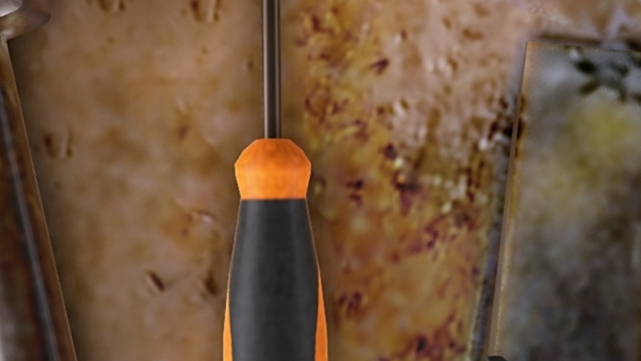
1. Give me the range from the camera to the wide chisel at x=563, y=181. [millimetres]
192 millimetres or so.
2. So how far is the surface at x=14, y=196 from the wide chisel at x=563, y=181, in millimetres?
That's roughly 159 millimetres.
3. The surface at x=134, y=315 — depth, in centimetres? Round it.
Approximately 20 centimetres.
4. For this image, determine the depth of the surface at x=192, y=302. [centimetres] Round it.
Its depth is about 20 centimetres.
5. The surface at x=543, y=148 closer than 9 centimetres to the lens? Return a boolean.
False
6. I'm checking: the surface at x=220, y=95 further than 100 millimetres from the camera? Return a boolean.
True
